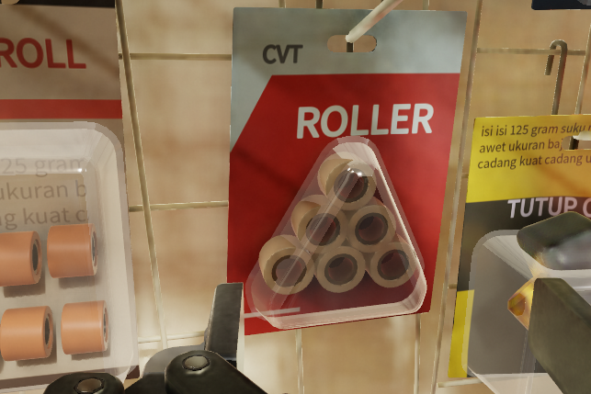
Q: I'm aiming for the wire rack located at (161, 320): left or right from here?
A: Left
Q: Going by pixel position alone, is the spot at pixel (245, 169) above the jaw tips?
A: Yes
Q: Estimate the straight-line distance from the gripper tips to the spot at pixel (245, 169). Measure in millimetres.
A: About 62mm
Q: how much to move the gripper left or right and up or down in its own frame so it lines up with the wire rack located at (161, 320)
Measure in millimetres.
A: Left 70mm and down 25mm
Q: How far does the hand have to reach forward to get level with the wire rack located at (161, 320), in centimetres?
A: About 3.7cm
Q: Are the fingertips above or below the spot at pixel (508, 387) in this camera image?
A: Above
